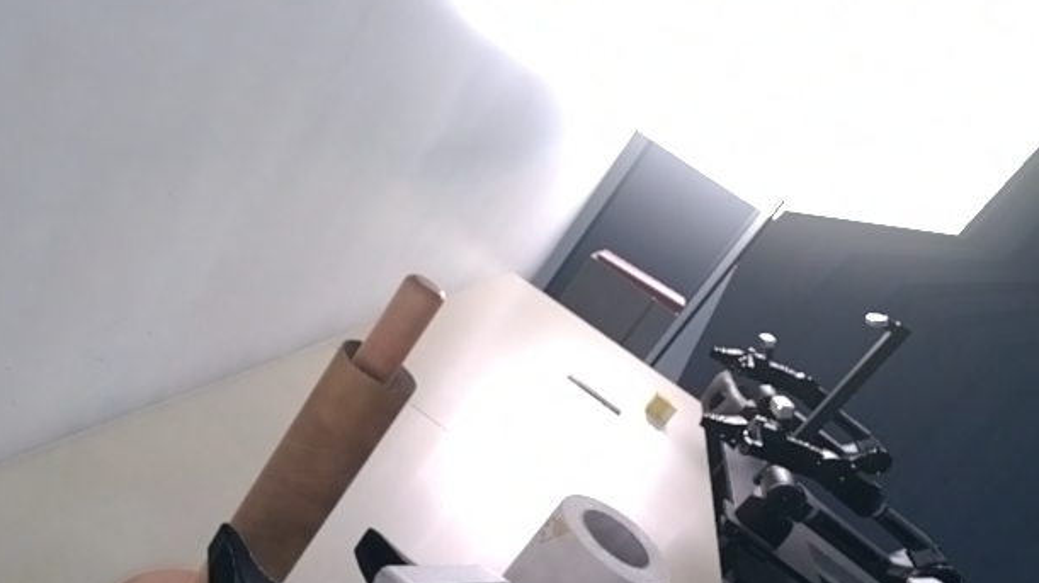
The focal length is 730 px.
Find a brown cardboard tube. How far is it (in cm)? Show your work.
Pixel: (284, 515)
Endpoints: (284, 436), (352, 482)
Size in pixels = √((352 − 284)² + (482 − 436)²) = 82 px
Actual size ≈ 4.8 cm
Depth = focal length × actual size / size in pixels = 730 × 4.8 / 82 = 42.7 cm
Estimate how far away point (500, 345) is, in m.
1.555
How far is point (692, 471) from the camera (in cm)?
156.9
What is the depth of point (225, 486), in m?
0.683
